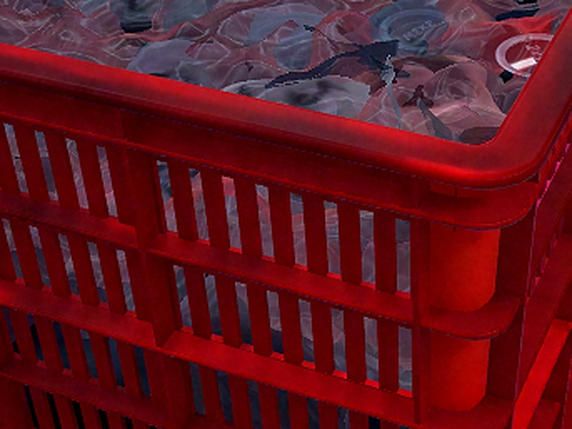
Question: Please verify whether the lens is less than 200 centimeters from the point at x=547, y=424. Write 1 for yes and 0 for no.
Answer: 1

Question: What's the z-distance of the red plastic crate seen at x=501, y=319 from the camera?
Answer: Relative to the camera, the red plastic crate seen at x=501, y=319 sits at a depth of 57.0 centimeters.

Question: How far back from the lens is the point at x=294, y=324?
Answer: From the viewpoint of this photo, the point at x=294, y=324 is 62.7 centimeters away.

